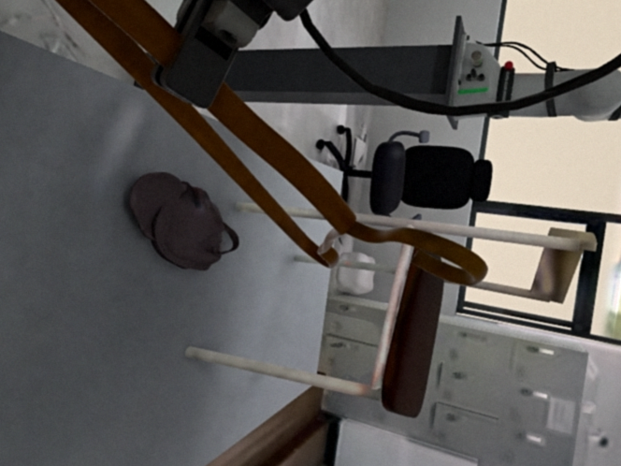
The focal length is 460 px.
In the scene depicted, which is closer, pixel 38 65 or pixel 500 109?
pixel 500 109

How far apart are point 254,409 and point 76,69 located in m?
0.933

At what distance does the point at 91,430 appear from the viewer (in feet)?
2.347

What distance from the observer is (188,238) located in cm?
82.9

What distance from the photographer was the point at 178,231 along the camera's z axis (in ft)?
2.637

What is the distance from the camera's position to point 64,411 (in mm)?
664

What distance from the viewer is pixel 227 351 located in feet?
3.452

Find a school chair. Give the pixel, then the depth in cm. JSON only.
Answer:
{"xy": [558, 266], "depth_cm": 99.1}

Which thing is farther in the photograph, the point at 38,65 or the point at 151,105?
the point at 151,105

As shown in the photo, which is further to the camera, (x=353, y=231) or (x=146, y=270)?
(x=146, y=270)

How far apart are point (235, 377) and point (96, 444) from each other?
1.322 ft

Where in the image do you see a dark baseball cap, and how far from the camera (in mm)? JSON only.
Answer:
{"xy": [188, 217], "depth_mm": 818}

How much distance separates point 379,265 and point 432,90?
487mm

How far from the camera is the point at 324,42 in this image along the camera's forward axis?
247 millimetres

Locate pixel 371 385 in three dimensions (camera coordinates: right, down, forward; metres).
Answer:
(0.102, 0.260, 0.772)

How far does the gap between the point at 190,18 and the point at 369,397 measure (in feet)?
2.316

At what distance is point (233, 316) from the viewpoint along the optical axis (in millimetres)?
1054

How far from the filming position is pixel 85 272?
0.665 m

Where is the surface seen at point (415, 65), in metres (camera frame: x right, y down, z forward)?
(0.282, -0.450, 1.232)
